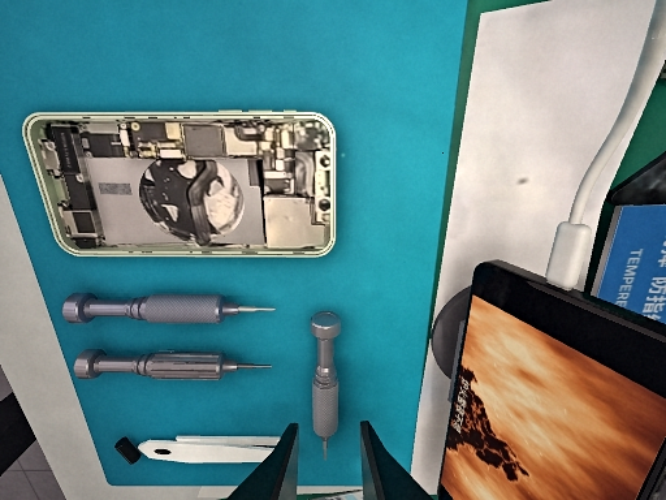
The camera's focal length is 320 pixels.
What's the camera depth reading for the phone stand at 452,315? (in cm) Roughly is fine. Answer in a sentence. -> The range from the camera to the phone stand at 452,315 is 18 centimetres.
What distance separates the purple-grey screwdriver at 185,306 from the camera? (in cm) Roughly is fine. Answer in a sentence. -> The scene depth at the purple-grey screwdriver at 185,306 is 17 centimetres.
Compute the depth of the opened phone at 262,180 in camera coordinates. (in cm) Roughly is fine. Answer in a sentence. -> From the viewpoint of this photo, the opened phone at 262,180 is 16 centimetres away.
How long would a straight line from the point at 332,29 to the opened phone at 262,180 be? (in cm) Roughly is fine. Answer in a sentence. -> The point at 332,29 and the opened phone at 262,180 are 7 centimetres apart.
The charging plug at 578,238 from the grey screwdriver at 177,361, distance? (in cm) Roughly is fine. Answer in a sentence. -> The distance separating the charging plug at 578,238 and the grey screwdriver at 177,361 is roughly 20 centimetres.
Measure the straight-line distance from the white cable at 632,100 to the purple-grey screwdriver at 185,306. (in cm) Roughly is fine. Answer in a sentence. -> Measured in 3D, the distance from the white cable at 632,100 to the purple-grey screwdriver at 185,306 is 19 centimetres.
How far off is the point at 527,113 from whoever took this picture? (in cm) Roughly is fine. Answer in a sentence. -> The z-distance from the camera to the point at 527,113 is 15 centimetres.
Which is further into the scene, the charging plug at 578,238 or the white cable at 632,100? Answer in a sentence. -> Of the two, the charging plug at 578,238 and the white cable at 632,100, the farther is the charging plug.
